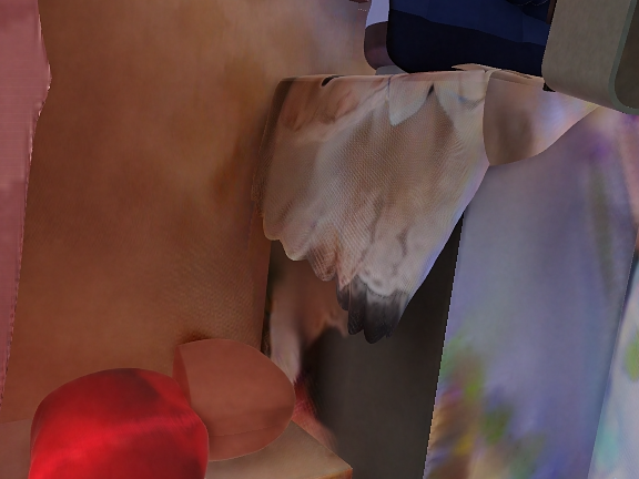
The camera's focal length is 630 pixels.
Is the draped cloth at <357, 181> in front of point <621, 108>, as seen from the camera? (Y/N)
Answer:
N
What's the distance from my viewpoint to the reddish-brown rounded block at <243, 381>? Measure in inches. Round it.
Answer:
About 22 inches
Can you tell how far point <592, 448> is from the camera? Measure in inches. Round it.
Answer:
About 26 inches
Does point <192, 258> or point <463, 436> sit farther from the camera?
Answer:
Point <192, 258>
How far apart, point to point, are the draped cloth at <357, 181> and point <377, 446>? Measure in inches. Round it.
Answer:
About 9 inches
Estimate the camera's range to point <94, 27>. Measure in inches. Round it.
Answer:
About 23 inches
